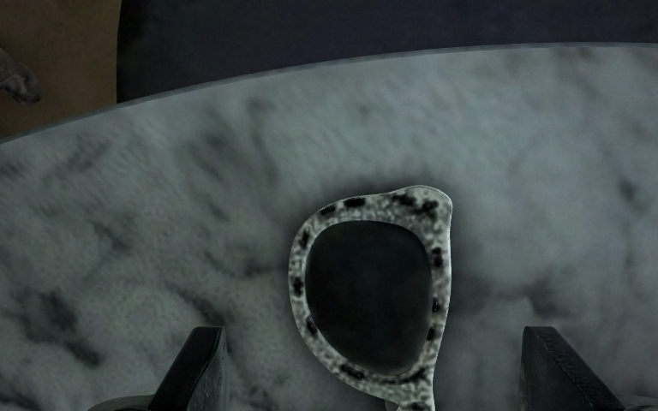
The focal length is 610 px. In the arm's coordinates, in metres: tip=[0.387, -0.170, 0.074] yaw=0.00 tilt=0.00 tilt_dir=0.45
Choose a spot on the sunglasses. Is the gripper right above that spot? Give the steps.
Sunglasses: at (361, 318)
Going straight down, the gripper lands at: (363, 320)
Error right in the image ≈ 0.000 m
Error up in the image ≈ 0.001 m
Image right, in the arm's axes = (cos(yaw), sin(yaw)) = (cos(0.00), sin(0.00)) = (1.000, 0.000)
Image up, in the arm's axes = (-sin(yaw), cos(yaw)) = (0.000, 1.000)
Move = error right × image right + error up × image up = 0.000 × (1.000, 0.000) + 0.001 × (0.000, 1.000) = (0.000, 0.001) m
Goal = tip + move = (0.387, -0.170) + (0.000, 0.001) = (0.387, -0.169) m
Length of the move = √(0.000² + 0.001²) = 0.001 m
Lined up (within 0.02 m)? 0.001 < 0.02, so yes
